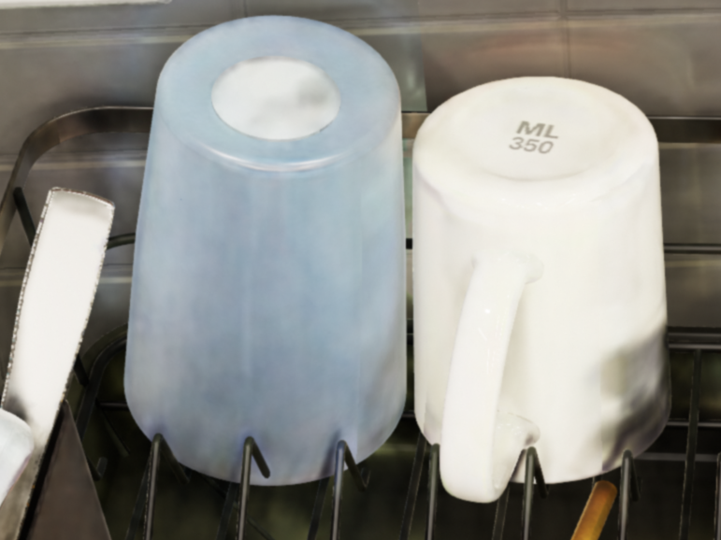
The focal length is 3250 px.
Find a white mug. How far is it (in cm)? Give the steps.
Position in the image: (513, 319)
Opposite edges: (525, 76), (547, 483)
Span in the image = √((547 − 525)² + (483 − 76)²) = 408 px
True span ≈ 12.1 cm
Depth = focal length × true span / span in the image = 3250 × 12.1 / 408 = 96.4 cm
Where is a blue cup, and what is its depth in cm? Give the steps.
Position in the image: (217, 291)
Opposite edges: (134, 250), (405, 250)
Span in the image = 405 − 134 = 271 px
True span ≈ 8.0 cm
Depth = focal length × true span / span in the image = 3250 × 8.0 / 271 = 95.9 cm
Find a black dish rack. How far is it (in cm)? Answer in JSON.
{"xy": [39, 145], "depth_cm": 101.1}
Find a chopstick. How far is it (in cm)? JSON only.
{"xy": [585, 533], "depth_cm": 94.7}
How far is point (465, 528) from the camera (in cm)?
100.7
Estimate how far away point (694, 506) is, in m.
1.004
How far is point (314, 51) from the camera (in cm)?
94.6
